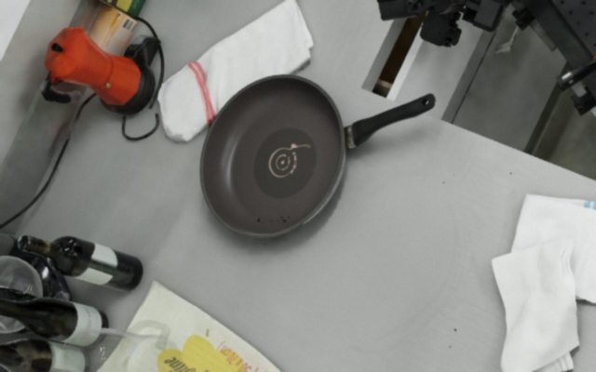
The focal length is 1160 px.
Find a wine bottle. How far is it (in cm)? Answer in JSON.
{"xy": [75, 259], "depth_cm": 211.8}
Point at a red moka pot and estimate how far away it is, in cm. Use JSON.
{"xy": [101, 67], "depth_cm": 226.3}
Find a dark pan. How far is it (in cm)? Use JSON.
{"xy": [261, 165], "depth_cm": 219.7}
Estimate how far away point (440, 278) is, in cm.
195.5
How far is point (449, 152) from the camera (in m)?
2.006
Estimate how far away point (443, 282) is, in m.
1.949
